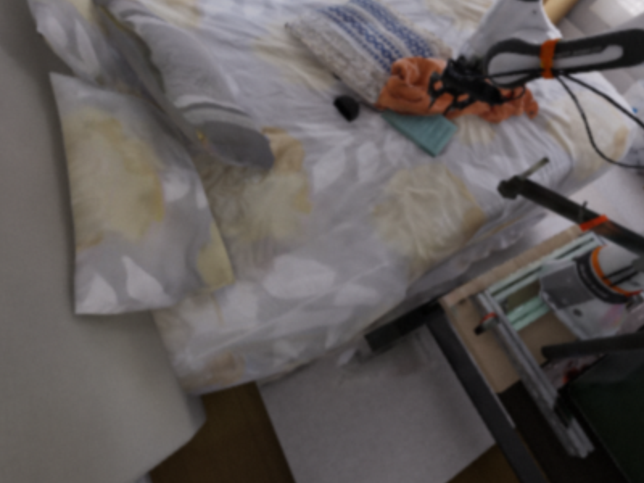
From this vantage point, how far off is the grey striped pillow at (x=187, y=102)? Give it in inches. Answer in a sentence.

Its depth is about 33.1 inches.

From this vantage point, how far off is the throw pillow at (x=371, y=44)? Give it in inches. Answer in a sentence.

Its depth is about 49.0 inches.

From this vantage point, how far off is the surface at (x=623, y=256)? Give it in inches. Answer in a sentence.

Its depth is about 33.9 inches.

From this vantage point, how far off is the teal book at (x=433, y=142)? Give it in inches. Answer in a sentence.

Its depth is about 49.5 inches.

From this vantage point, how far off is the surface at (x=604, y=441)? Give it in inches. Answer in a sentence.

Its depth is about 37.8 inches.

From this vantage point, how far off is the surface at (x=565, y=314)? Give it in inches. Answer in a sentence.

Its depth is about 40.4 inches.

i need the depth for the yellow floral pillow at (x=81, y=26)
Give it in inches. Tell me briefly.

About 30.7 inches.

